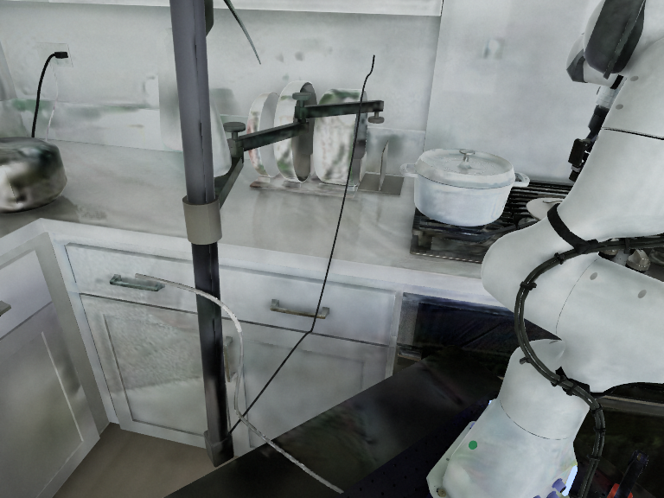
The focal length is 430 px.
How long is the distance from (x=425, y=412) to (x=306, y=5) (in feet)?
2.698

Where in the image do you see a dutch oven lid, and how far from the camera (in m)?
[476, 169], 1.044 m

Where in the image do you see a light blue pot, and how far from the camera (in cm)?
(446, 205), 100.6 cm

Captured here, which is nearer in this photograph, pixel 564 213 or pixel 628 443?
pixel 564 213

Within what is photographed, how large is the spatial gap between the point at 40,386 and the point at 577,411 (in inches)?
52.24

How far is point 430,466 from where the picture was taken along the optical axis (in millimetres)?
737

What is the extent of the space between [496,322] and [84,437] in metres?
1.335

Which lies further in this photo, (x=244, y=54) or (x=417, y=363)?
(x=244, y=54)

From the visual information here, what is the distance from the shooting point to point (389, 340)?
3.522 feet

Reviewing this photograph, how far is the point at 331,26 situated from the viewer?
1.349m

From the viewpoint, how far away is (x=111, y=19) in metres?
1.491

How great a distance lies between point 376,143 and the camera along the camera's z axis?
1.468m

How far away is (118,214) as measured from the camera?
1.145 metres

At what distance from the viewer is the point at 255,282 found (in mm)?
1080

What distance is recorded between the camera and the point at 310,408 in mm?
1265

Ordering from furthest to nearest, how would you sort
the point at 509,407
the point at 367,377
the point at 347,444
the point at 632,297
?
the point at 367,377 → the point at 347,444 → the point at 509,407 → the point at 632,297

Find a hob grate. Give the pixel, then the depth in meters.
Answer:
[424, 239], 1.015 meters

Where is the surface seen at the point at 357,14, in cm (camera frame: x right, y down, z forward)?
(7.8, -71.8, 131.7)

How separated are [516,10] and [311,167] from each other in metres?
0.739

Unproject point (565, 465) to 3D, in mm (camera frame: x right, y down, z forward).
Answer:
(327, 303, 602)
